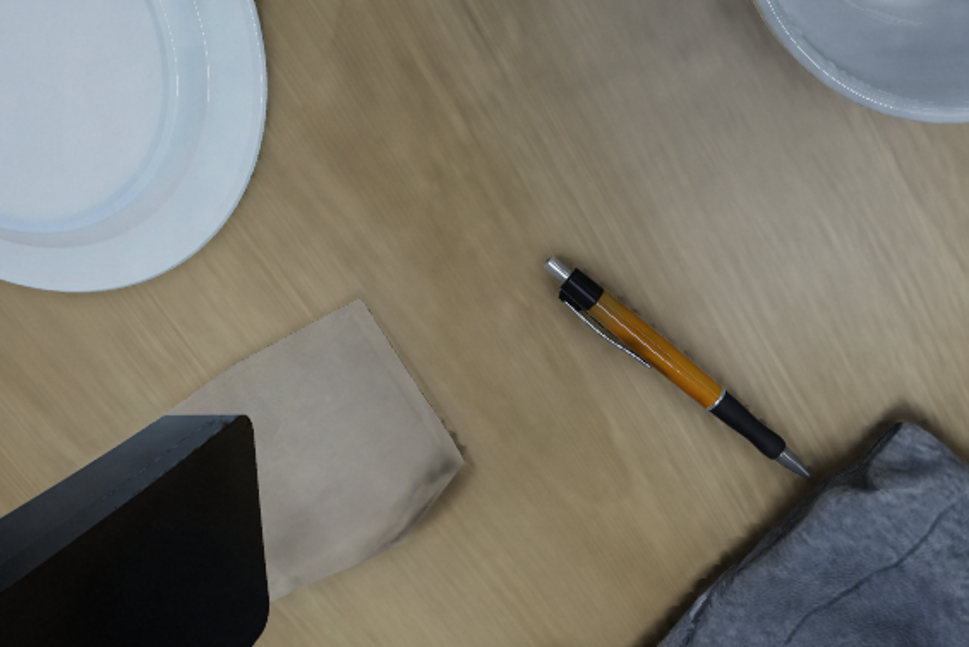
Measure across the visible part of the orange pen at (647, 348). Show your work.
Real span ≈ 13.8 cm
Edges: (543, 265), (809, 477)
Apparent span = sqrt((809 - 543)^2 + (477 - 265)^2) = 340 px
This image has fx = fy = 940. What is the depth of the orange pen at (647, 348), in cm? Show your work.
Depth = focal length * real span / apparent span = 940 * 13.8 / 340 = 38.2 cm
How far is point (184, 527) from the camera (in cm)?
7.4
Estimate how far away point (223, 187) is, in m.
0.359
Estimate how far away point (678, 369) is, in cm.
36.7
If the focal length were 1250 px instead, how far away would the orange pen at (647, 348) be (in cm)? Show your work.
Depth = focal length * real span / apparent span = 1250 * 13.8 / 340 = 50.7 cm
